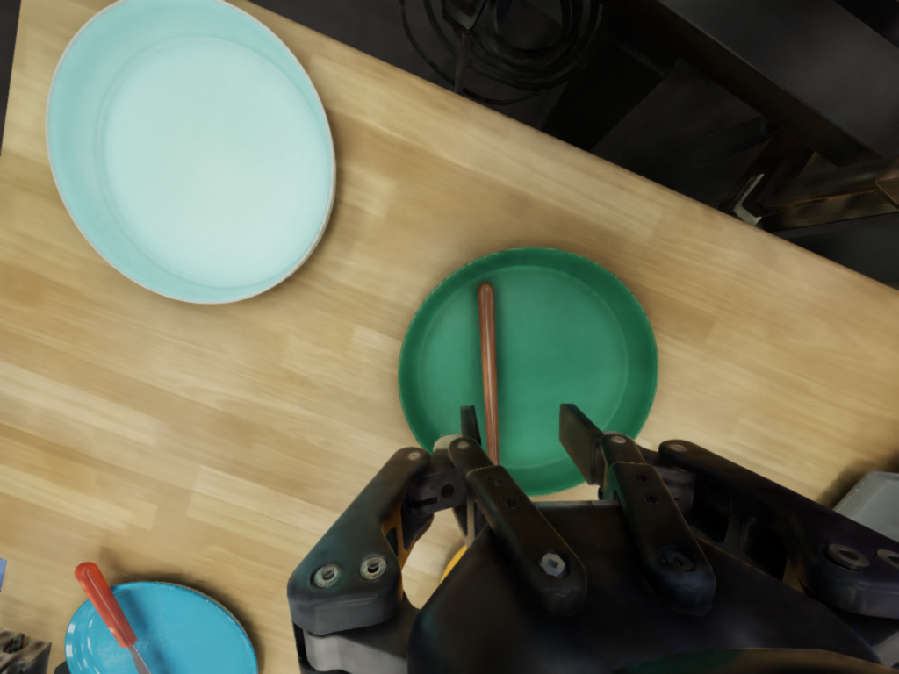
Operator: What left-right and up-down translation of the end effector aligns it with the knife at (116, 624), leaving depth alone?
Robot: Left by 322 millimetres, then down by 218 millimetres
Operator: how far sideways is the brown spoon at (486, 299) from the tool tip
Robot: Left by 9 millimetres
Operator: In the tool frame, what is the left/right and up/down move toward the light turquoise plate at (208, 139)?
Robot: Left by 203 millimetres, then up by 169 millimetres
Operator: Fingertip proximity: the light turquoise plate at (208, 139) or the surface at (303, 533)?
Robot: The surface at (303, 533)
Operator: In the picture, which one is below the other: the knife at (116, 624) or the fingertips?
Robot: The knife at (116, 624)
